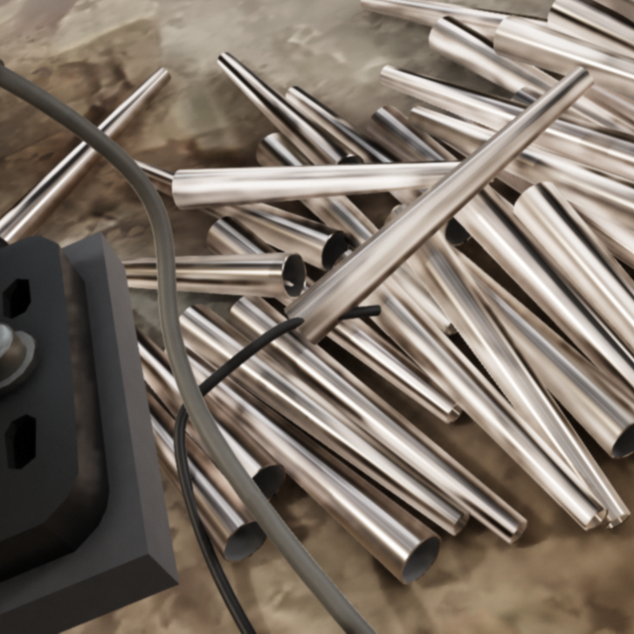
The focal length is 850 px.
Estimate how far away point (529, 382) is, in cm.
31.7
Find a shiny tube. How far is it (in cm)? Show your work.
Pixel: (425, 219)
Endpoints: (297, 328), (578, 66)
Apparent size = √((578 − 297)² + (328 − 66)²) = 384 px
True size ≈ 15.7 cm
Distance from the camera = focal length × true size / apparent size = 850 × 15.7 / 384 = 34.8 cm
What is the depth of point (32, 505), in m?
0.130
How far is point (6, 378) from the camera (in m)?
0.146
